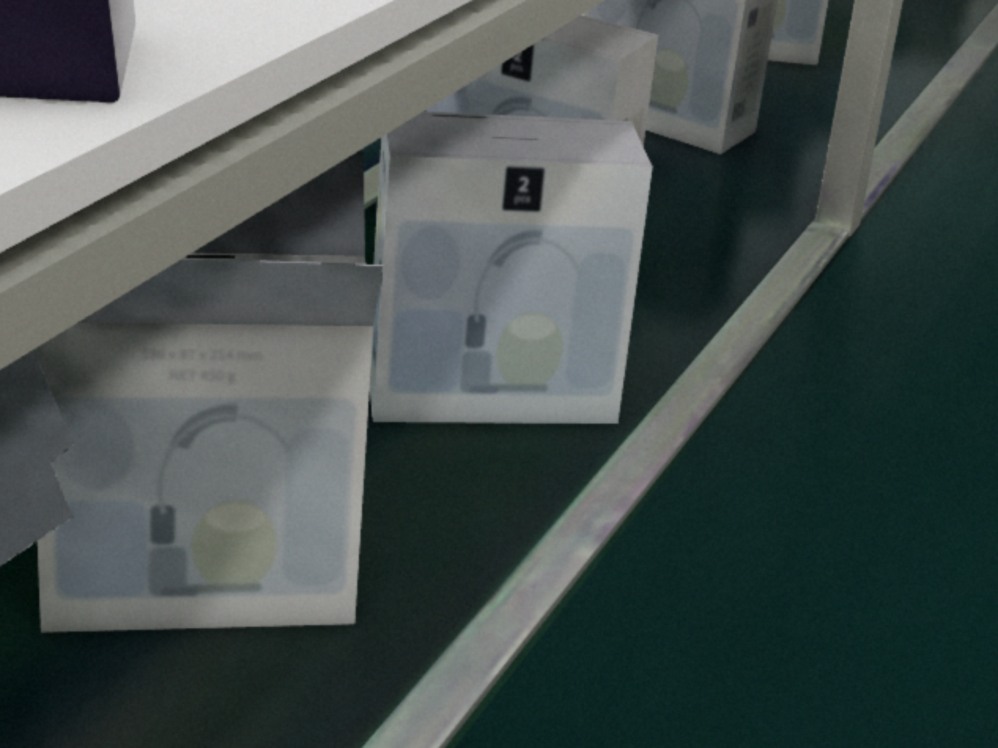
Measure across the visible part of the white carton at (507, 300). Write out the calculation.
Actual size ≈ 23.2 cm
Edge pixels: (502, 423), (517, 116)
Size in the image = sqrt((517 - 502)^2 + (423 - 116)^2) = 307 px
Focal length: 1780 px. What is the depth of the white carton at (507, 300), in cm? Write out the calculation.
Distance from the camera = focal length * actual size / size in the image = 1780 * 23.2 / 307 = 134.5 cm
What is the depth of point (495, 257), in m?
1.285
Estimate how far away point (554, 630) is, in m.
1.130
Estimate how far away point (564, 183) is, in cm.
126.9
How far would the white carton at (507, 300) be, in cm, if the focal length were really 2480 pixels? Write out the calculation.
Distance from the camera = focal length * actual size / size in the image = 2480 * 23.2 / 307 = 187.4 cm
